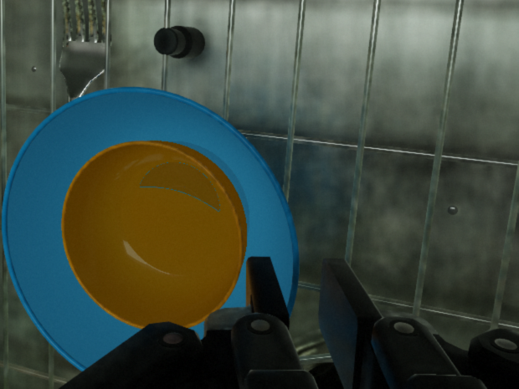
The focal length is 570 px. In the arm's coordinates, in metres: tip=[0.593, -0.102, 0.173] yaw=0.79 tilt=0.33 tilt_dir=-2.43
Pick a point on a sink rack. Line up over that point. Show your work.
Sink rack: at (187, 48)
Where the gripper would land: (331, 206)
Error right in the picture ≈ -0.062 m
Error up in the picture ≈ 0.068 m
Picture right, in the arm's axes = (cos(yaw), sin(yaw)) = (cos(0.79), sin(0.79)) = (0.704, 0.710)
Picture up, in the arm's axes = (-sin(yaw), cos(yaw)) = (-0.710, 0.704)
Move = error right × picture right + error up × picture up = -0.062 × (0.704, 0.710) + 0.068 × (-0.710, 0.704) = (-0.092, 0.004) m
Goal = tip + move = (0.593, -0.102) + (-0.092, 0.004) = (0.501, -0.098) m
Length of the move = √((-0.092)² + 0.004²) = 0.092 m
Lined up before the move (within 0.02 m)? 0.092 ≥ 0.02, so no
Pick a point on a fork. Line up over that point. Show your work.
Fork: at (78, 53)
Where the gripper would land: (331, 206)
Error right in the picture ≈ -0.110 m
Error up in the picture ≈ 0.064 m
Picture right, in the arm's axes = (cos(yaw), sin(yaw)) = (cos(0.79), sin(0.79)) = (0.704, 0.710)
Picture up, in the arm's axes = (-sin(yaw), cos(yaw)) = (-0.710, 0.704)
Move = error right × picture right + error up × picture up = -0.110 × (0.704, 0.710) + 0.064 × (-0.710, 0.704) = (-0.123, -0.033) m
Goal = tip + move = (0.593, -0.102) + (-0.123, -0.033) = (0.470, -0.135) m
Length of the move = √((-0.123)² + (-0.033)²) = 0.127 m
Lined up before the move (within 0.02 m)? 0.127 ≥ 0.02, so no
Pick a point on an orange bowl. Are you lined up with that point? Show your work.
Orange bowl: at (169, 275)
Where the gripper would land: (331, 206)
Error right in the picture ≈ -0.063 m
Error up in the picture ≈ -0.029 m
Picture right, in the arm's axes = (cos(yaw), sin(yaw)) = (cos(0.79), sin(0.79)) = (0.704, 0.710)
Picture up, in the arm's axes = (-sin(yaw), cos(yaw)) = (-0.710, 0.704)
Move = error right × picture right + error up × picture up = -0.063 × (0.704, 0.710) + (-0.029) × (-0.710, 0.704) = (-0.024, -0.065) m
Goal = tip + move = (0.593, -0.102) + (-0.024, -0.065) = (0.569, -0.167) m
Length of the move = √((-0.024)² + (-0.065)²) = 0.069 m
Lined up (within 0.02 m)? 0.069 ≥ 0.02, so no
